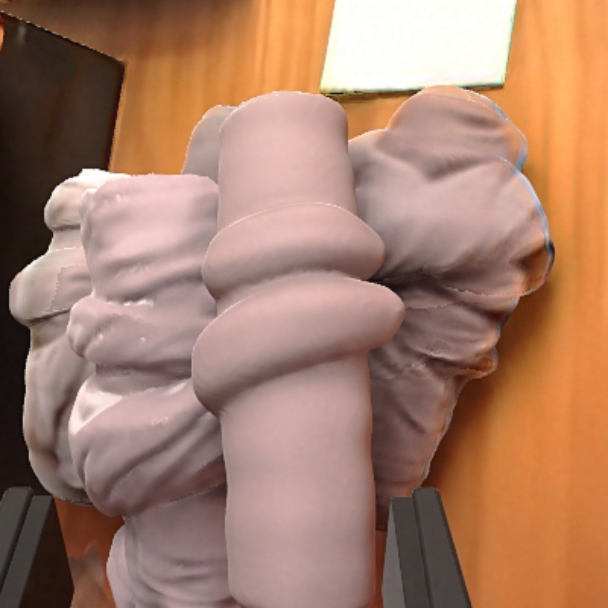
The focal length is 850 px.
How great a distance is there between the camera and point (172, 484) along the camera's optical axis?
0.651 ft

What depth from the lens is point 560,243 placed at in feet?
0.698

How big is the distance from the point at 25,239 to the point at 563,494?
228 mm

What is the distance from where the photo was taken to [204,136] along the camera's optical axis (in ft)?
0.844

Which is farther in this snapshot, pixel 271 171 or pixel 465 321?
pixel 465 321

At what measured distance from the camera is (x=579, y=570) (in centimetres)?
19.8

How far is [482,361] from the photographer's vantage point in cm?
20.6

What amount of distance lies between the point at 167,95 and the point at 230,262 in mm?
187

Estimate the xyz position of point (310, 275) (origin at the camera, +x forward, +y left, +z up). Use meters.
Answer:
(0.170, -0.001, 0.006)

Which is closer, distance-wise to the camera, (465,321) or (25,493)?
(25,493)

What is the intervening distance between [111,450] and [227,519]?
3.6 centimetres

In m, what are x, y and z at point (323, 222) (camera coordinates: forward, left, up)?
(0.170, -0.004, 0.016)

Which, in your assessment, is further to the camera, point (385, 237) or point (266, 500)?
point (385, 237)

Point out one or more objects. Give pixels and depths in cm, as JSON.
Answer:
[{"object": "rolled mauve-grey cloth", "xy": [312, 475], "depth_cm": 16.6}]

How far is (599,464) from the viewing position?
0.650 feet

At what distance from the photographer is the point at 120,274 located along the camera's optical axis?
0.669 feet

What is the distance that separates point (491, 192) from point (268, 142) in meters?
0.052

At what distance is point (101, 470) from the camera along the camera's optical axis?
20.2cm
